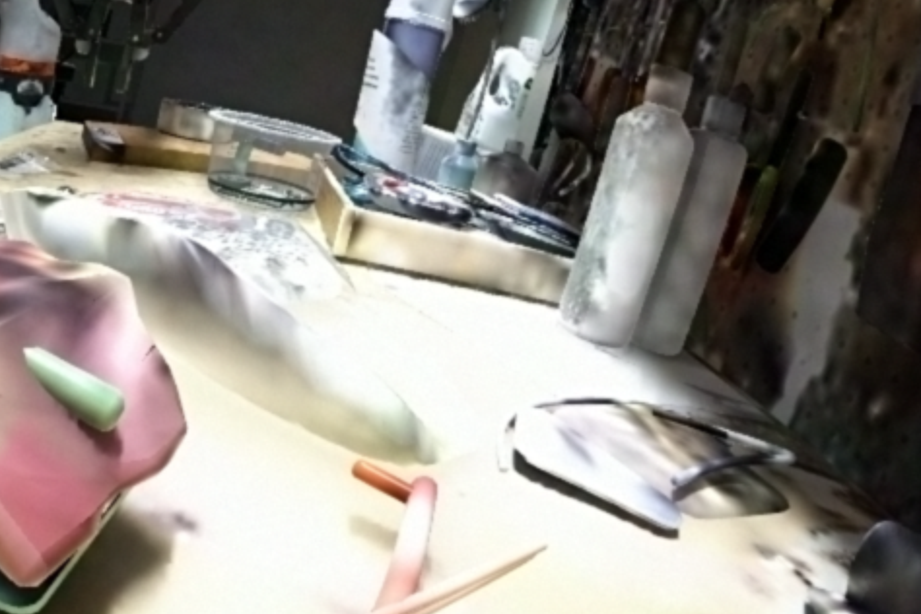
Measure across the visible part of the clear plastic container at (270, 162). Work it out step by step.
Physical size: about 9.7 cm
Edge pixels: (209, 150), (322, 174)
Apparent size = sqrt((322 - 209)^2 + (174 - 150)^2) = 116 px
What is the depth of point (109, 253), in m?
0.212
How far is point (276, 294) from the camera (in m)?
0.343
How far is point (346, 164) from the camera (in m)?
0.594
